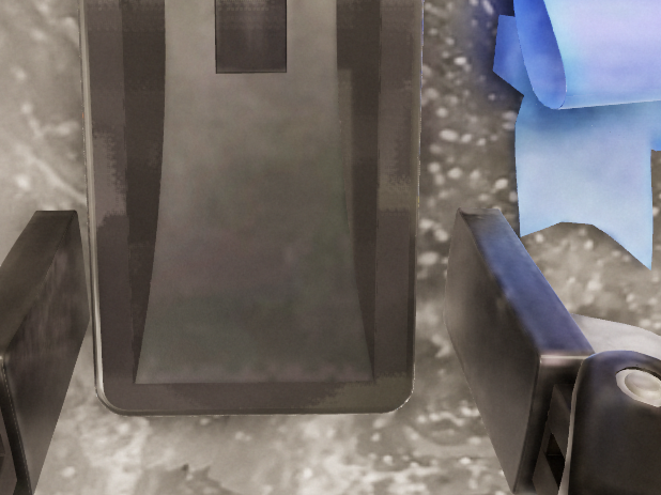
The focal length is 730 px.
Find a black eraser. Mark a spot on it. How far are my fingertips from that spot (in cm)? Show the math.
Where the fingertips would meet: pixel (264, 248), depth ~ 12.3 cm
Black eraser: pixel (260, 152), depth ~ 10.4 cm
Ahead = object depth - fingertip depth = 10.4 - 12.3 = -1.9 cm
Right of the fingertips ~ -0.1 cm
Down from the fingertips ~ -1.6 cm
Total distance = sqrt(ahead**2 + right**2 + down**2) = sqrt((-1.9)**2 + (-0.1)**2 + (-1.6)**2) = 2.5 cm
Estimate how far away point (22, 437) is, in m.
0.086
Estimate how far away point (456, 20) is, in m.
0.128
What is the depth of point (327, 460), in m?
0.140
